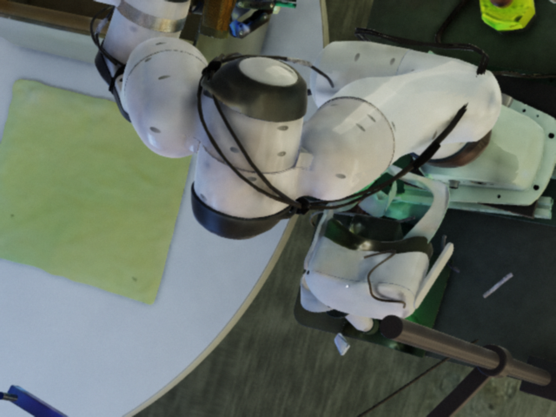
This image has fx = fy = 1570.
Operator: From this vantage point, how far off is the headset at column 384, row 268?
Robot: 2.21 m
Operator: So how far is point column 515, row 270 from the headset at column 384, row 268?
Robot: 0.26 m
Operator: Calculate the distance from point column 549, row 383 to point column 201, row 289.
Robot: 0.62 m
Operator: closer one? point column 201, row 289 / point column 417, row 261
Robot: Point column 417, row 261
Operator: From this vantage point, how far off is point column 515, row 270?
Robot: 2.37 m
